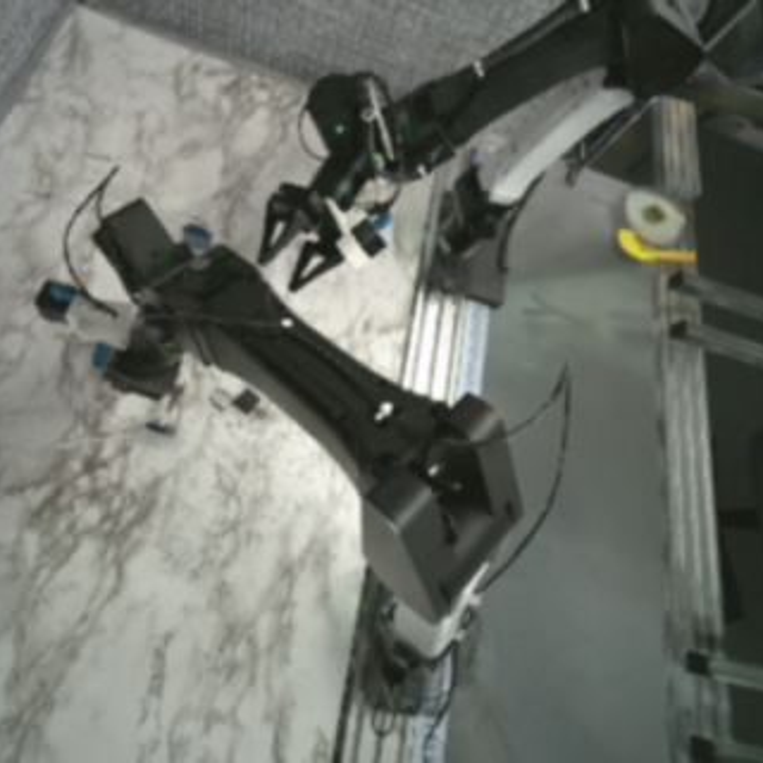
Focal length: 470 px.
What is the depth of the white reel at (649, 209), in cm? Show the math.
True span ≈ 14.1 cm
Endpoints: (634, 187), (673, 245)
Span in the image = √((673 − 634)² + (245 − 187)²) = 70 px
Distance from the camera = focal length × true span / span in the image = 470 × 14.1 / 70 = 94.7 cm
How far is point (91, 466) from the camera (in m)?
0.62
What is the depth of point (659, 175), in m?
1.07
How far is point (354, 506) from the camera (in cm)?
67.3
